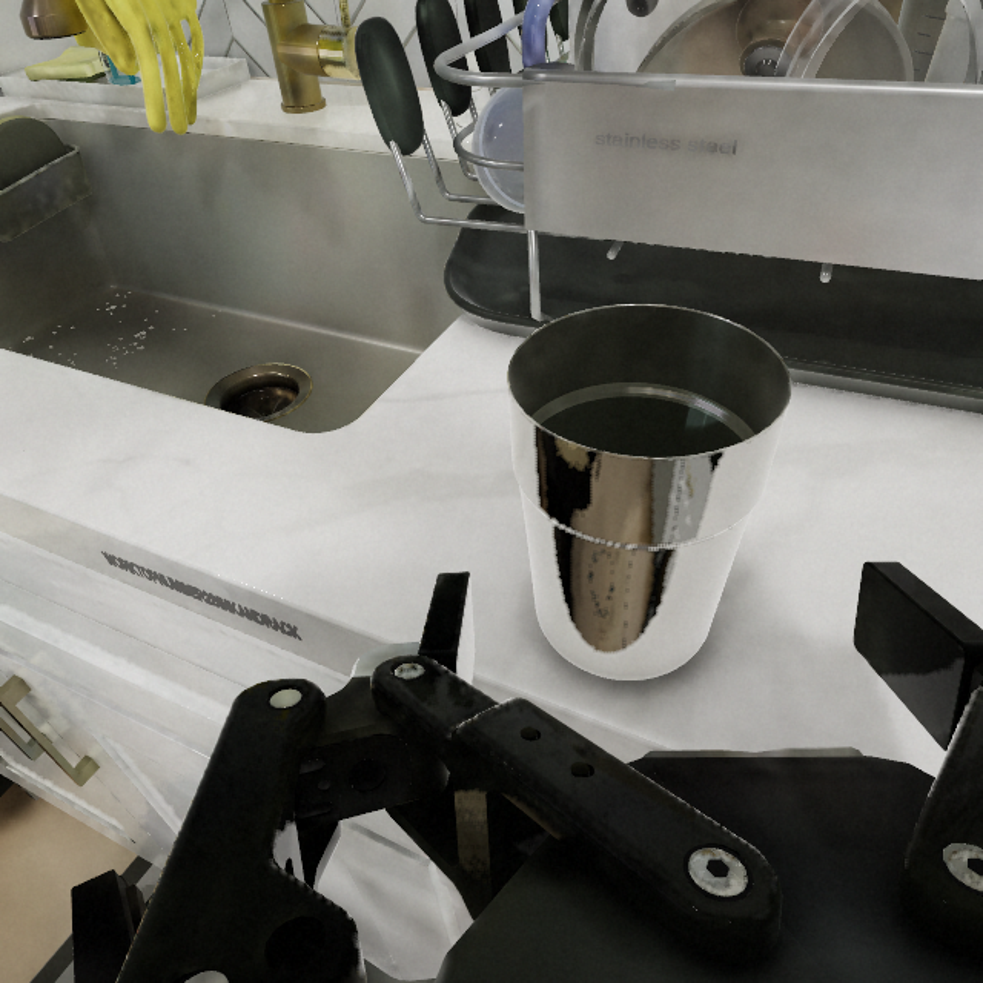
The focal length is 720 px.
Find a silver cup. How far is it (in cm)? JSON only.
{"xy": [625, 461], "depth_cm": 15.5}
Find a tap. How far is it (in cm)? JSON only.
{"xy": [301, 36], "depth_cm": 68.5}
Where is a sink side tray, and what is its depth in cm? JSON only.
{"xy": [26, 89], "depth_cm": 84.1}
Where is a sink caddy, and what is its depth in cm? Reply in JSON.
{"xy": [45, 186], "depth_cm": 82.1}
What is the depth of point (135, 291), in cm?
96.7
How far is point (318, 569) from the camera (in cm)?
26.7
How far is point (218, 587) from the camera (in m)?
0.27
